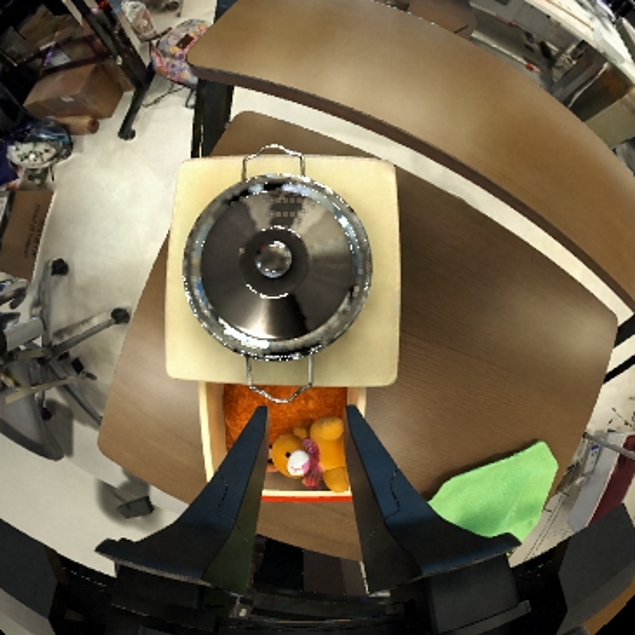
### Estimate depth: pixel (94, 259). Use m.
Roughly 0.97 m.

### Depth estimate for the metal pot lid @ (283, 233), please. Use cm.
Somewhere near 15 cm.

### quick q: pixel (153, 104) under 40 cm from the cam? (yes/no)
No.

